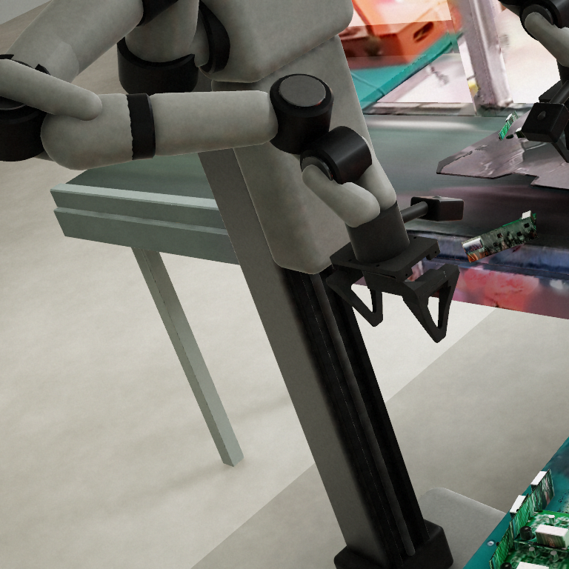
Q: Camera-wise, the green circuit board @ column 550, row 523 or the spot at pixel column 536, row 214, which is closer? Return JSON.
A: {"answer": "green circuit board @ column 550, row 523"}
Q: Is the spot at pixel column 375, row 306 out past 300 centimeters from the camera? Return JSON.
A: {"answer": false}
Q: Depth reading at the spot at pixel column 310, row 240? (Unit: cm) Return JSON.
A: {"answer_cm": 145}
